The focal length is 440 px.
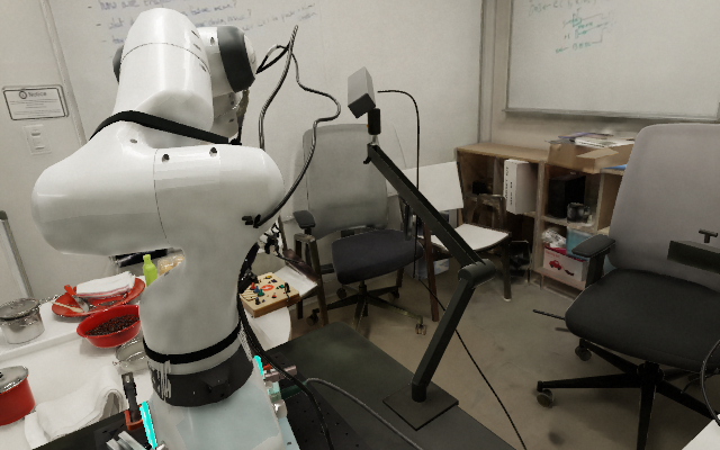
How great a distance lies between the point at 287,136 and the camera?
2419mm

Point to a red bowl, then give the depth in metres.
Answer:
[116, 338], 1.101 metres

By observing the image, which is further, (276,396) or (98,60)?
(98,60)

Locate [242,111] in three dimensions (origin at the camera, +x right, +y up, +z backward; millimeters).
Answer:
(-214, 206, -796)

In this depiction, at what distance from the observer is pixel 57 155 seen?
1894mm

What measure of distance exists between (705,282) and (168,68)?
6.447ft

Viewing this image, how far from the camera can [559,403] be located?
6.085ft

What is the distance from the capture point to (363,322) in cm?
253.9

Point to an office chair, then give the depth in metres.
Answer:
(334,182), 2.428 metres

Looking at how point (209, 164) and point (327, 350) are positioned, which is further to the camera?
point (327, 350)

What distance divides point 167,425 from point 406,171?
2365mm

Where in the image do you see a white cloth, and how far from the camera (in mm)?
(89, 288), 1390 mm

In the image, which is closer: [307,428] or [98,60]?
[307,428]

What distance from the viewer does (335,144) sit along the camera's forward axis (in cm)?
243.1

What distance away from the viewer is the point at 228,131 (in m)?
0.864

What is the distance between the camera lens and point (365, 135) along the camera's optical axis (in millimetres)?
2449

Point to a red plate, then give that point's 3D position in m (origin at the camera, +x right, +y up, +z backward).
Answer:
(60, 311), at (-0.891, -0.256, -1.302)

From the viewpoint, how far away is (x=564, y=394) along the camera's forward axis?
6.242 ft

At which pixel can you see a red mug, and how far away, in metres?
(20, 395), 0.891 metres

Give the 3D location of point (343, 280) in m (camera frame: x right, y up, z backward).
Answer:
(-0.079, -0.269, -2.114)

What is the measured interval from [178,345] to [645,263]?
75.57 inches

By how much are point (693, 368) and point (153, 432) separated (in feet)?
5.162
